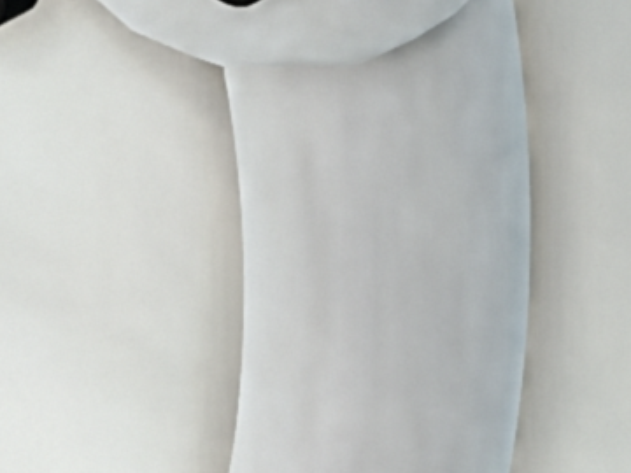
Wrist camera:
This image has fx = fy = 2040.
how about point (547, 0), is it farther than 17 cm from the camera yes
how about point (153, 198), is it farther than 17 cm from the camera yes
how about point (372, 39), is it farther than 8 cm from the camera yes
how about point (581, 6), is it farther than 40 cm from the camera no
